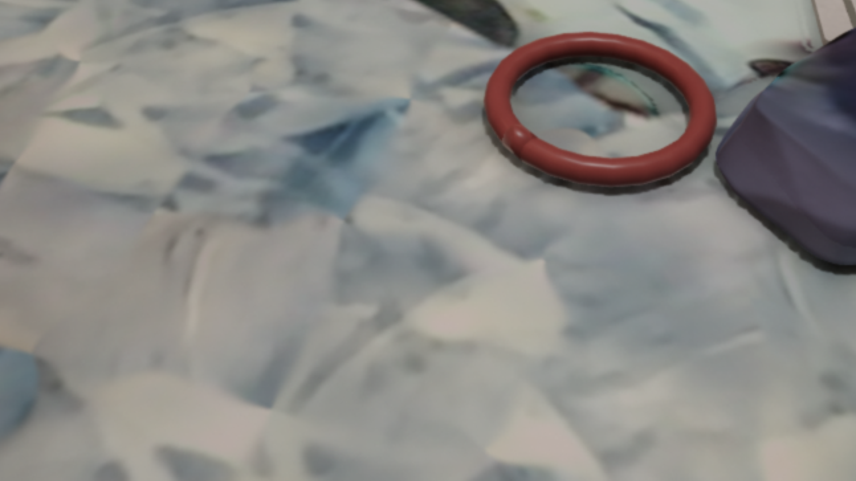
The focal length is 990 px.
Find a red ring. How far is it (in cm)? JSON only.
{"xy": [575, 47], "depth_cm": 31.0}
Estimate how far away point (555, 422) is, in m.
0.215
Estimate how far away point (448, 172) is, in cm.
27.4
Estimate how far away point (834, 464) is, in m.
0.209
